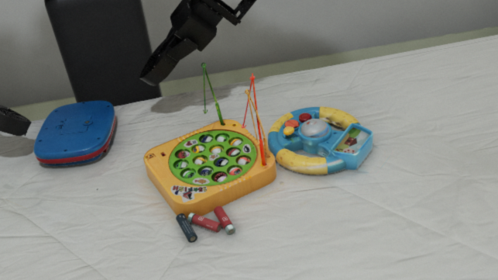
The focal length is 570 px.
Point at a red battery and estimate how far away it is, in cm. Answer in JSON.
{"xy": [224, 219], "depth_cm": 80.5}
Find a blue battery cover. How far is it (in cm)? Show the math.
Pixel: (80, 122)
Opposite edges: (63, 126), (92, 122)
Size in pixels = √((92 − 63)² + (126 − 122)²) = 29 px
Physical size ≈ 5.2 cm
Distance = focal length × physical size ÷ size in pixels = 570 × 5.2 ÷ 29 = 102.2 cm
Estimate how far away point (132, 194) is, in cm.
88.4
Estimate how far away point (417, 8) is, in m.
2.291
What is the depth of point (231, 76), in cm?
228.6
